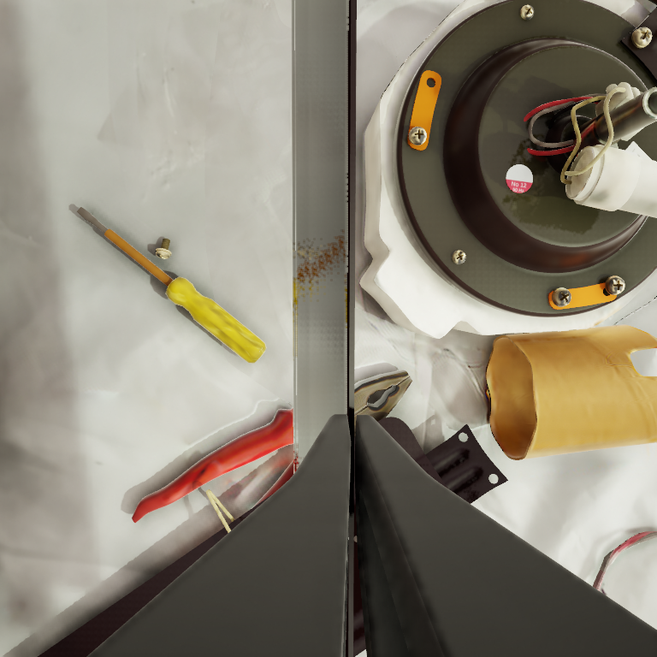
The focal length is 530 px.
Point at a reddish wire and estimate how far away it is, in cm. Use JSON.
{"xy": [650, 535], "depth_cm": 39.2}
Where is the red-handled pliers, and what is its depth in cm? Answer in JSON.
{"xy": [249, 441], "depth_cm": 34.7}
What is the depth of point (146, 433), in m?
0.354
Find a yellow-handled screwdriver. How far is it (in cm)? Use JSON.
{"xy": [180, 295], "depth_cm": 33.6}
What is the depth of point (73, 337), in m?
0.344
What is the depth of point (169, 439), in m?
0.356
